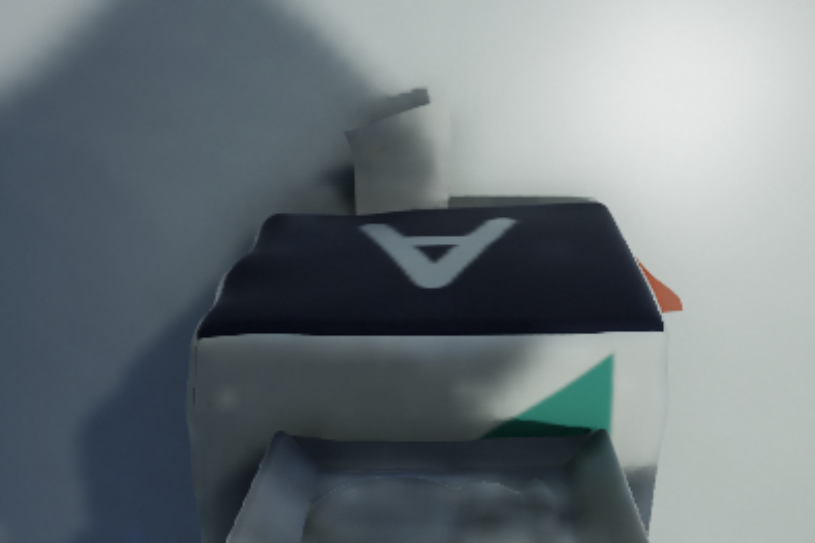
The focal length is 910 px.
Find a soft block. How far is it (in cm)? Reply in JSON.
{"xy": [372, 347], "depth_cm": 13.8}
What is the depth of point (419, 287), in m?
0.154
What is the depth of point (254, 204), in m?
0.212
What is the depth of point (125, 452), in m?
0.235
